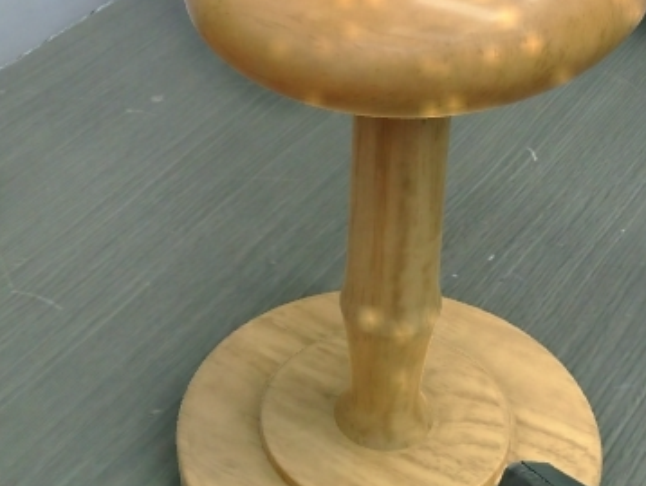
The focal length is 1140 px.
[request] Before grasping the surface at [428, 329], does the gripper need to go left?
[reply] No.
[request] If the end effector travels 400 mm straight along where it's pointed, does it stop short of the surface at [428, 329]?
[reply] No.
